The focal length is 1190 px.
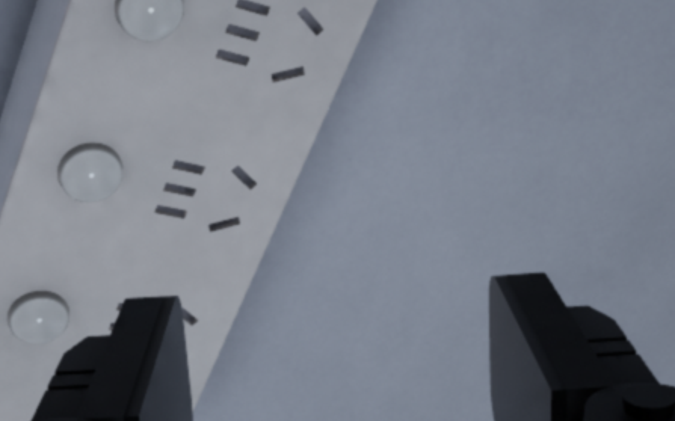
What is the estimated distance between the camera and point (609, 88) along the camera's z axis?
34.7 cm

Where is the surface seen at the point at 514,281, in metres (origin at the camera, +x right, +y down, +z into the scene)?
(0.022, 0.009, 0.152)

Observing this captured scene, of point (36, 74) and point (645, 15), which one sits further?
point (645, 15)

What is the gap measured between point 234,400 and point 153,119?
0.413 feet

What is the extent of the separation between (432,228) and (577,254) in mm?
53

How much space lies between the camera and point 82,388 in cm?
13.8

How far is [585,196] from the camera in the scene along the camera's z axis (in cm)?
36.6

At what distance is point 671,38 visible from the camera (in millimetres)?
344

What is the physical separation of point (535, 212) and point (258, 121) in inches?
4.55

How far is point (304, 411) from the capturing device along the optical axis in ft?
1.248

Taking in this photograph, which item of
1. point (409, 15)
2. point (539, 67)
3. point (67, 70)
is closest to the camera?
point (67, 70)

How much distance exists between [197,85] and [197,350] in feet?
0.255

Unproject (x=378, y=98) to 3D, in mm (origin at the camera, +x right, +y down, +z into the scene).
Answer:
(11, -30, 326)

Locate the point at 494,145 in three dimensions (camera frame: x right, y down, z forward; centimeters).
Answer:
(4.5, -1.9, 34.6)

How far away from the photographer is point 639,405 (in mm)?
113

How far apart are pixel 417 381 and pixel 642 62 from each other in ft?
0.403

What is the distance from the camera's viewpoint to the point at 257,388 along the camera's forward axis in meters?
0.370

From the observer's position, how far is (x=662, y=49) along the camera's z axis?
34.5 centimetres

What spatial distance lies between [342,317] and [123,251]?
9.5 centimetres

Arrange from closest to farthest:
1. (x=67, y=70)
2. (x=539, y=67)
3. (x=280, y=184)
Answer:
(x=67, y=70) → (x=280, y=184) → (x=539, y=67)

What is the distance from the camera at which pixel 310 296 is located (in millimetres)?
356

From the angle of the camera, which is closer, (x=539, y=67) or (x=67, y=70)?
(x=67, y=70)
